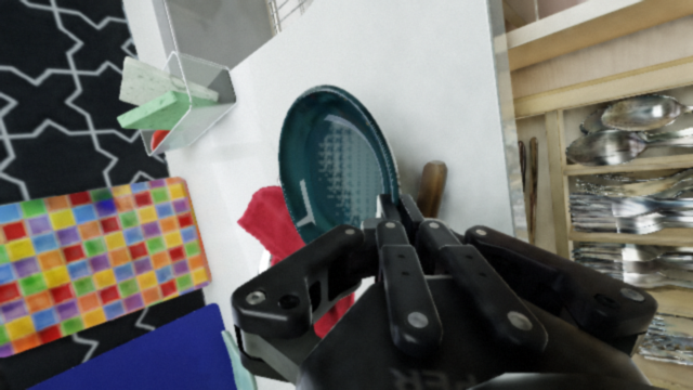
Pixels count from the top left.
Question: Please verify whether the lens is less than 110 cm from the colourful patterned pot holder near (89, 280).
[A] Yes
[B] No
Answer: [A] Yes

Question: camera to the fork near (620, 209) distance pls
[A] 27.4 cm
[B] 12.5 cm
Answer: [A] 27.4 cm

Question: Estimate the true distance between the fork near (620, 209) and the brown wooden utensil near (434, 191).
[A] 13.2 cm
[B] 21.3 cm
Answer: [B] 21.3 cm

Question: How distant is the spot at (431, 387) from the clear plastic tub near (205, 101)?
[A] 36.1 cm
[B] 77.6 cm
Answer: [A] 36.1 cm

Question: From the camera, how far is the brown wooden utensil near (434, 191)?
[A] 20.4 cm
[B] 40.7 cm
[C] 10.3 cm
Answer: [A] 20.4 cm

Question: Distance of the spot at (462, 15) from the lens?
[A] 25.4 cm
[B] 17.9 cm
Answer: [B] 17.9 cm

